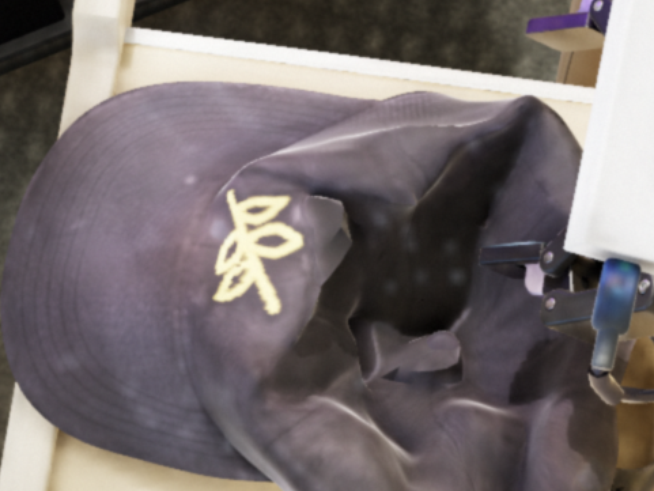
Input: Find the real distance, not the image one, between the spot at pixel (113, 18) and the spot at pixel (347, 120).
Output: A straight line from the spot at pixel (113, 18) to the spot at pixel (347, 120) would be 0.1 meters long.
Input: How far back from the lens is the spot at pixel (347, 120)?
Output: Measured from the camera, the spot at pixel (347, 120) is 1.2 meters away.
Input: distance camera the spot at pixel (488, 323)
Output: The camera sees the spot at pixel (488, 323) at a depth of 1.2 meters.
Input: distance camera the spot at pixel (325, 182)
Output: By my estimate, the spot at pixel (325, 182) is 1.2 meters from the camera.
Input: What's the z-distance of the spot at pixel (473, 201) from the camera?
Output: The camera sees the spot at pixel (473, 201) at a depth of 1.2 meters.
Input: Depth of the spot at pixel (207, 193) from the viewer?
Output: The spot at pixel (207, 193) has a depth from the camera of 1.2 meters.
Input: 3 meters — is the spot at pixel (113, 18) closer than that to the camera?
Output: yes
